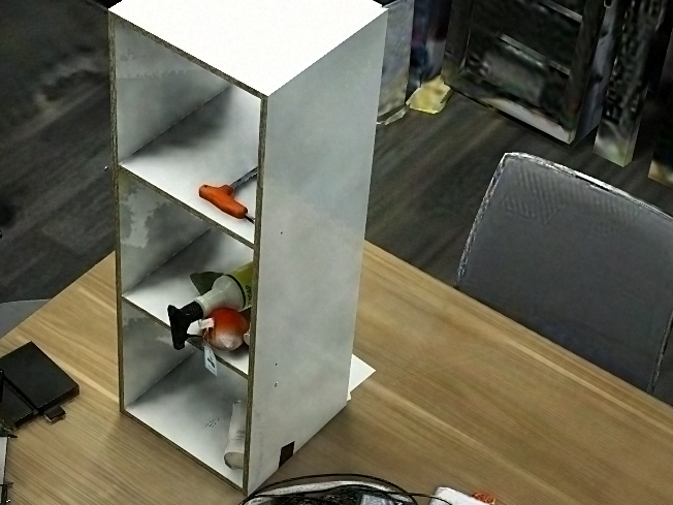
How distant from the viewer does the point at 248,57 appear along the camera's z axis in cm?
255.0

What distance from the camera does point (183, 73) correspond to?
2844mm

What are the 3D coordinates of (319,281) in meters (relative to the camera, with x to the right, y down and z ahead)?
(-0.029, 0.049, 2.924)

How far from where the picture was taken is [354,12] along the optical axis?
265.1 cm

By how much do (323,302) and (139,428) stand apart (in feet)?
1.567

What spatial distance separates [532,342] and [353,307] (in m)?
0.505

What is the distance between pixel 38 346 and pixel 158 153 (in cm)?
67.3

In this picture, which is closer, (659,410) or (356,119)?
(356,119)

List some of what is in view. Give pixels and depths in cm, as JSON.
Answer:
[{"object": "red-orange ball", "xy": [228, 329], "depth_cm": 289.2}, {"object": "flat black box", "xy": [37, 390], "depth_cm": 322.3}]

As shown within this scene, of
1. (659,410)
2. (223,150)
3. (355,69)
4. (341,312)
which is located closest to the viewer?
(355,69)

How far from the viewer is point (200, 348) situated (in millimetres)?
2945

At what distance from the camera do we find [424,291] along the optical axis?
352.4cm

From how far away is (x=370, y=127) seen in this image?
280.8 cm

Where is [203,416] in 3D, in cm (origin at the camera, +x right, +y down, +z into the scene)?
(-24.7, 30.5, 321.7)

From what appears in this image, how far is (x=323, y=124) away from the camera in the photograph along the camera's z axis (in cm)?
266.9

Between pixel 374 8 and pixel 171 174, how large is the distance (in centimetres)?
43.1

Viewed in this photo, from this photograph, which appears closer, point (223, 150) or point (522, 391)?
point (223, 150)

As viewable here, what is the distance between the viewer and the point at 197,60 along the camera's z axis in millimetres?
2543
